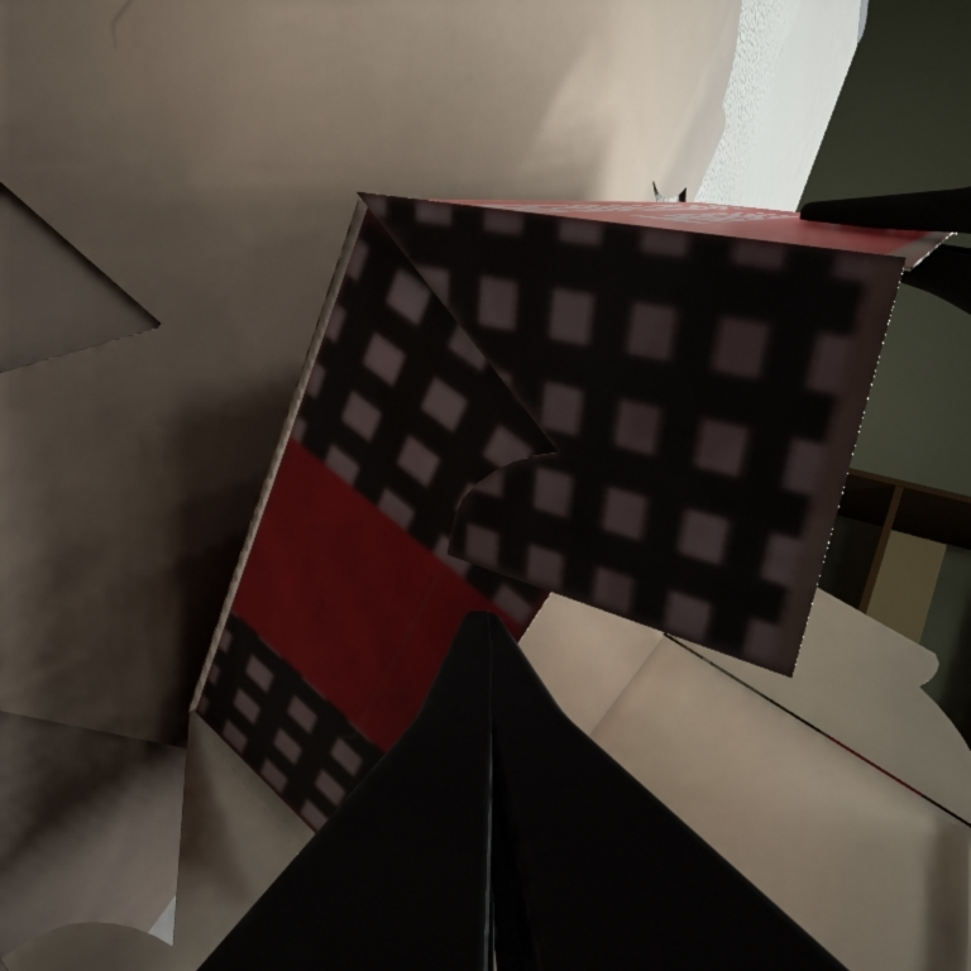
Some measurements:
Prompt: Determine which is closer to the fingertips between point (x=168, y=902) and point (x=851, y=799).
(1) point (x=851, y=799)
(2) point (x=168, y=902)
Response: 2

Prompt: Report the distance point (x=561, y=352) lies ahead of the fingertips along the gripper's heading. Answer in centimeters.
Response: 1.8 cm

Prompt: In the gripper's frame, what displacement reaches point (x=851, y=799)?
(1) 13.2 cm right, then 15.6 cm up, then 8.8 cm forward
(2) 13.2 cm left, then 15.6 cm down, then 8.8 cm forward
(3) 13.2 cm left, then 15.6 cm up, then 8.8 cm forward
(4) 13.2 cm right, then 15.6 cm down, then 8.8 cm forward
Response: 4

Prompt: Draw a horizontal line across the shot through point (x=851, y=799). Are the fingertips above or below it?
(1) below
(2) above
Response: 2

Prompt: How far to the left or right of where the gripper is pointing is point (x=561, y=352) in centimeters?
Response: 1.2 cm right

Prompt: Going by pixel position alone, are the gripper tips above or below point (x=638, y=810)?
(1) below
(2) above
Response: 2

